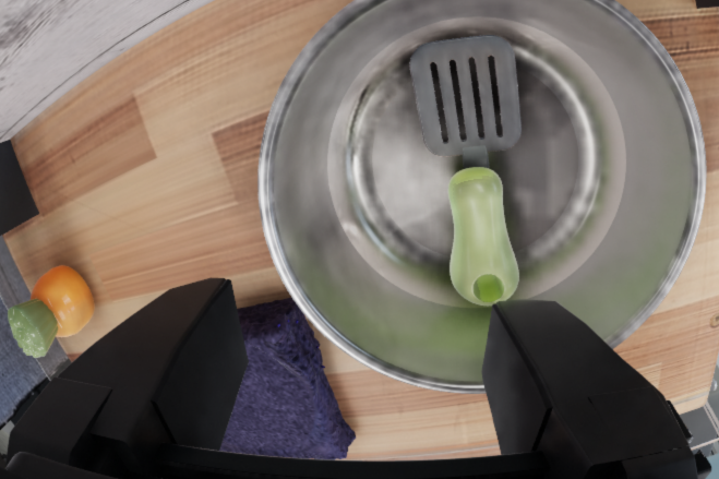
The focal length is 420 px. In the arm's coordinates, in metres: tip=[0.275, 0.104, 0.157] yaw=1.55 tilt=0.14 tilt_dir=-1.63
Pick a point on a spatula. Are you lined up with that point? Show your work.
Spatula: at (472, 188)
Where the gripper would land: (398, 200)
Error right in the picture ≈ 0.025 m
Error up in the picture ≈ 0.012 m
Picture right, in the arm's axes = (cos(yaw), sin(yaw)) = (cos(1.55), sin(1.55)) = (0.021, 1.000)
Picture up, in the arm's axes = (-sin(yaw), cos(yaw)) = (-1.000, 0.021)
Move = error right × picture right + error up × picture up = 0.025 × (0.021, 1.000) + 0.012 × (-1.000, 0.021) = (-0.011, 0.025) m
Goal = tip + move = (0.275, 0.104) + (-0.011, 0.025) = (0.264, 0.129) m
Length of the move = √((-0.011)² + 0.025²) = 0.027 m
Lined up (within 0.02 m)? 0.027 ≥ 0.02, so no
